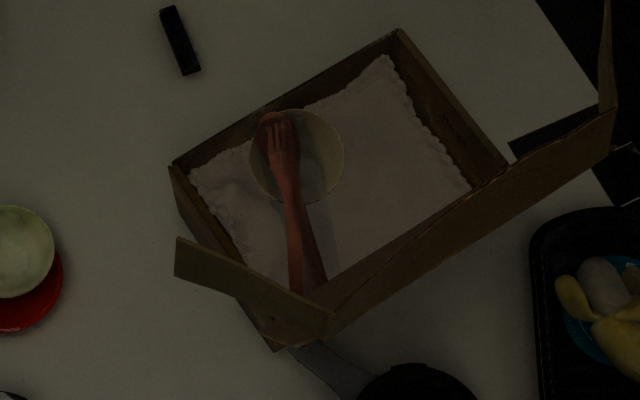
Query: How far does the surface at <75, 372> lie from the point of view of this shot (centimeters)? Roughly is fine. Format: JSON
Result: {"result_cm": 106}
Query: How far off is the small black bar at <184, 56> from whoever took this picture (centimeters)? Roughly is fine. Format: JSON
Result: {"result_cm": 117}
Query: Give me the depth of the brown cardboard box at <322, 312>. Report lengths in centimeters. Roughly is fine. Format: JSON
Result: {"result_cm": 76}
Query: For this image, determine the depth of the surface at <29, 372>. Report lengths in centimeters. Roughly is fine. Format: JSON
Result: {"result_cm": 106}
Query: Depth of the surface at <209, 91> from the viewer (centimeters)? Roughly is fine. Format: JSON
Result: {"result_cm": 117}
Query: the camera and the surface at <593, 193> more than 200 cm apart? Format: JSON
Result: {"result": false}
